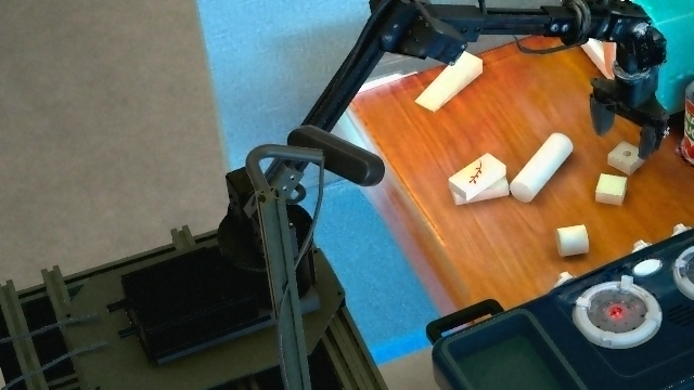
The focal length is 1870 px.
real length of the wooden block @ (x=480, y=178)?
0.2 feet
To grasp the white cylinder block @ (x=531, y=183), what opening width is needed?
0.1 feet
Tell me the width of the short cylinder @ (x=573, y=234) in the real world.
0.1 feet
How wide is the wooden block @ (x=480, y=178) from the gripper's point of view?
0.1 feet
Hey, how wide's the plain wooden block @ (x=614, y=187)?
0.1 feet
